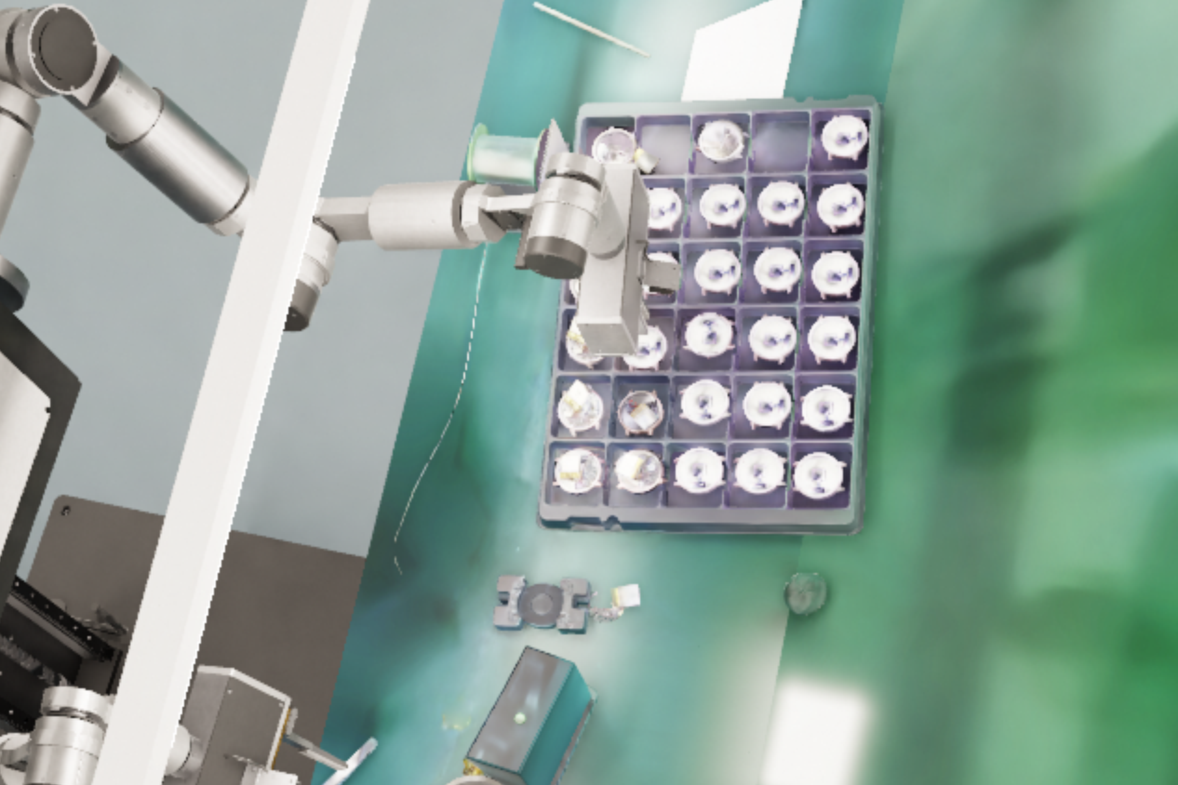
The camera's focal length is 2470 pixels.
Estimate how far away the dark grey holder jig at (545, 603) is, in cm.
237.9
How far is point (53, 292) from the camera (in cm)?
350.5
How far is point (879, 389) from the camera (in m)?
2.350
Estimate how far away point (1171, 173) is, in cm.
235.8
